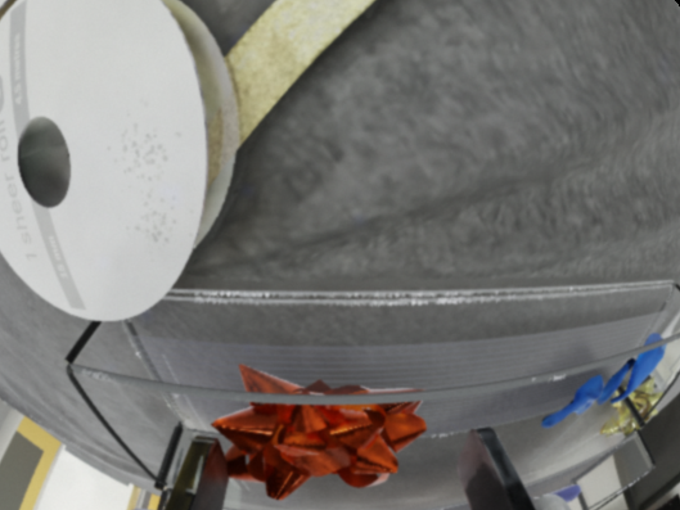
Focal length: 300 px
Measured from the camera, the white spool @ (62, 85) is 3 centimetres away.
Measured from the camera, the point at (631, 280) is 9 centimetres away.
Measured from the camera, the point at (84, 58) is 3 centimetres away.
Measured from the camera, the point at (442, 272) is 8 centimetres away.
Measured from the camera, the point at (485, 208) is 7 centimetres away.
Measured from the camera, the point at (653, 193) is 7 centimetres away.
